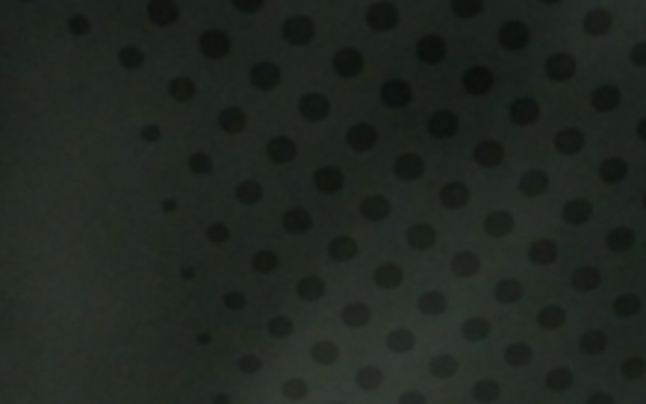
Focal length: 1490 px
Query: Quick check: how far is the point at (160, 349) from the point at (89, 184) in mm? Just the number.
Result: 17
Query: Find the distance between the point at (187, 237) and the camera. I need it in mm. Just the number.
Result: 123
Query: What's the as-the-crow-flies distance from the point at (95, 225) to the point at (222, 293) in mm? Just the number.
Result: 12
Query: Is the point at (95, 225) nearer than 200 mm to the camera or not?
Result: yes
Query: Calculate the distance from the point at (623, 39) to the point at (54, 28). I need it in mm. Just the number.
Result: 44
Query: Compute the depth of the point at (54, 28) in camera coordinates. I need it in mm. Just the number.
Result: 115
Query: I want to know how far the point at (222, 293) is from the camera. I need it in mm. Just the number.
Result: 126
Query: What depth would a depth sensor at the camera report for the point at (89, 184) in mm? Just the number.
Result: 121
